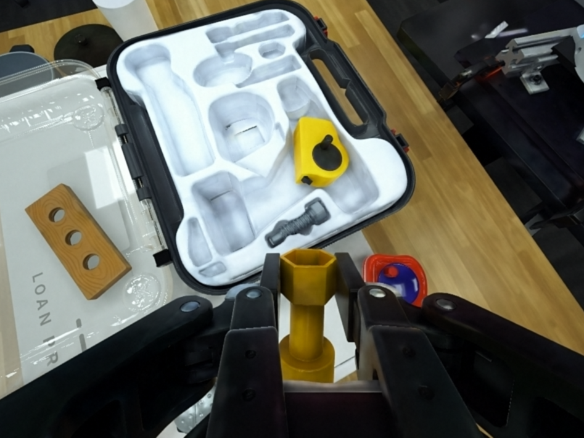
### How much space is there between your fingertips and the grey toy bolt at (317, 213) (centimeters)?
I'd put it at 8.7 centimeters.

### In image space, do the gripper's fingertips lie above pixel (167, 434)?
Yes.

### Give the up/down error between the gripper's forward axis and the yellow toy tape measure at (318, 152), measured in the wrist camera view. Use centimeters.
I'd say 6.1 centimeters up.

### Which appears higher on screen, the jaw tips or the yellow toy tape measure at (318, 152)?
In the camera image, the yellow toy tape measure at (318, 152) appears higher than the jaw tips.

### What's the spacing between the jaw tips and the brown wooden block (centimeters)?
Distance is 22.1 centimeters.

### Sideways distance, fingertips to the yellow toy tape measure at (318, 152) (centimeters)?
It's 1.7 centimeters to the right.

